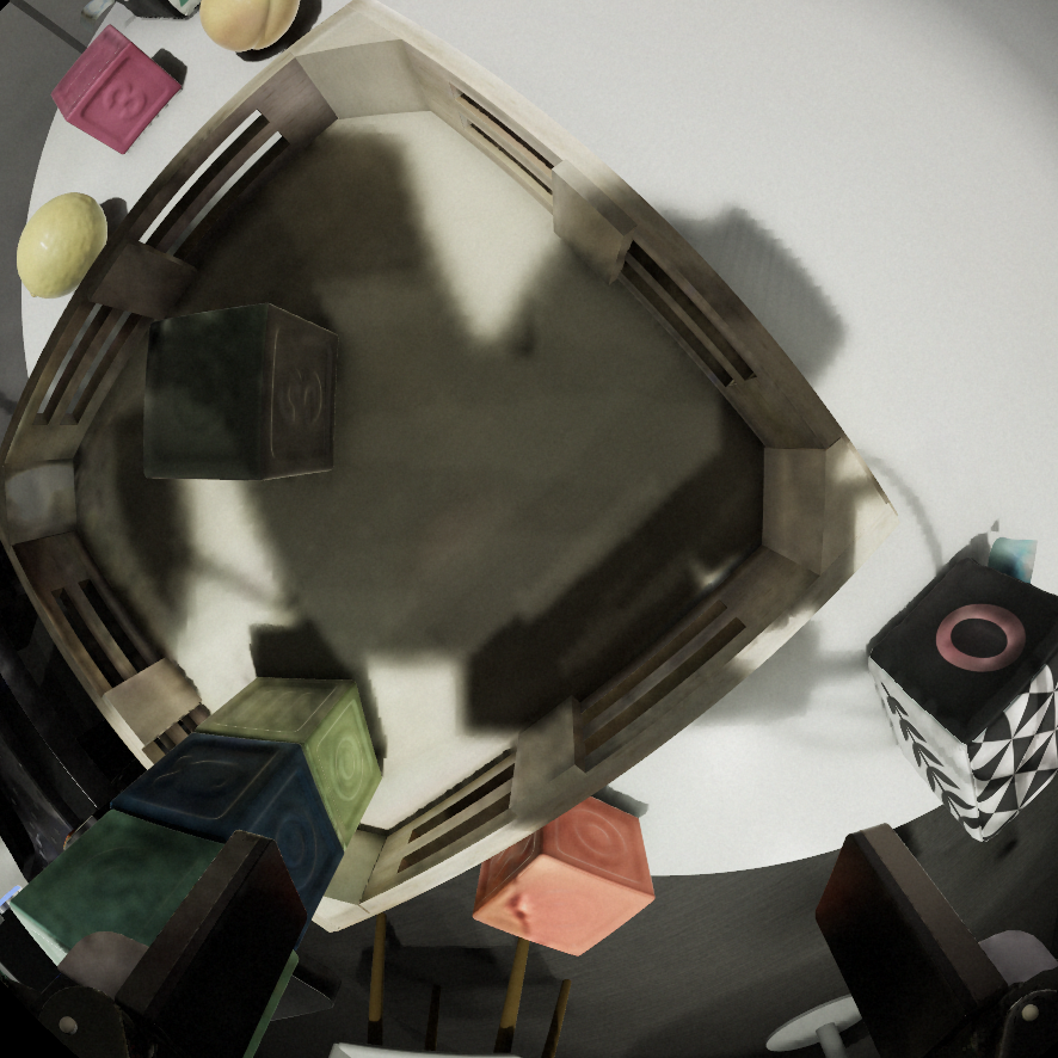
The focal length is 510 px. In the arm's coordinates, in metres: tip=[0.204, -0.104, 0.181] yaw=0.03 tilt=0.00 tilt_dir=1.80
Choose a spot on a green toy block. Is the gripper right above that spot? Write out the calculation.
Green toy block: pixel (339, 726)
Spot straight below the gripper: (560, 615)
Gap right in the image ≈ -0.086 m
Gap up in the image ≈ -0.042 m
Image right, in the arm's axes = (cos(yaw), sin(yaw)) = (cos(0.03), sin(0.03)) = (1.000, 0.030)
Image up, in the arm's axes = (-sin(yaw), cos(yaw)) = (-0.030, 1.000)
Move = gap right × image right + gap up × image up = -0.086 × (1.000, 0.030) + (-0.042) × (-0.030, 1.000) = (-0.085, -0.045) m
Goal = tip + move = (0.204, -0.104) + (-0.085, -0.045) = (0.119, -0.149) m
Distance to move = √((-0.085)² + (-0.045)²) = 0.096 m
Lined up (within 0.02 m)? 0.096 ≥ 0.02, so no
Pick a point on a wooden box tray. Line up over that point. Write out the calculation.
Wooden box tray: pixel (645, 463)
Spot straight below the gripper: (560, 615)
Gap right in the image ≈ 0.031 m
Gap up in the image ≈ 0.058 m
Image right, in the arm's axes = (cos(yaw), sin(yaw)) = (cos(0.03), sin(0.03)) = (1.000, 0.030)
Image up, in the arm's axes = (-sin(yaw), cos(yaw)) = (-0.030, 1.000)
Move = gap right × image right + gap up × image up = 0.031 × (1.000, 0.030) + 0.058 × (-0.030, 1.000) = (0.029, 0.059) m
Goal = tip + move = (0.204, -0.104) + (0.029, 0.059) = (0.233, -0.045) m
Distance to move = √(0.029² + 0.059²) = 0.066 m
Lined up before the move (within 0.02 m)? 0.066 ≥ 0.02, so no
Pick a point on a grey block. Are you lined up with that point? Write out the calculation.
Grey block: pixel (259, 377)
Spot straight below the gripper: (560, 615)
Gap right in the image ≈ -0.088 m
Gap up in the image ≈ 0.086 m
Image right, in the arm's axes = (cos(yaw), sin(yaw)) = (cos(0.03), sin(0.03)) = (1.000, 0.030)
Image up, in the arm's axes = (-sin(yaw), cos(yaw)) = (-0.030, 1.000)
Move = gap right × image right + gap up × image up = -0.088 × (1.000, 0.030) + 0.086 × (-0.030, 1.000) = (-0.091, 0.083) m
Goal = tip + move = (0.204, -0.104) + (-0.091, 0.083) = (0.113, -0.021) m
Distance to move = √((-0.091)² + 0.083²) = 0.123 m
Lined up (within 0.02 m)? 0.123 ≥ 0.02, so no
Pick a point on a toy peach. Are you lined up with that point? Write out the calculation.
Toy peach: pixel (271, 7)
Spot straight below the gripper: (560, 615)
Gap right in the image ≈ -0.137 m
Gap up in the image ≈ 0.279 m
Image right, in the arm's axes = (cos(yaw), sin(yaw)) = (cos(0.03), sin(0.03)) = (1.000, 0.030)
Image up, in the arm's axes = (-sin(yaw), cos(yaw)) = (-0.030, 1.000)
Move = gap right × image right + gap up × image up = -0.137 × (1.000, 0.030) + 0.279 × (-0.030, 1.000) = (-0.145, 0.275) m
Goal = tip + move = (0.204, -0.104) + (-0.145, 0.275) = (0.059, 0.171) m
Distance to move = √((-0.145)² + 0.275²) = 0.311 m
Lined up (within 0.02 m)? 0.311 ≥ 0.02, so no
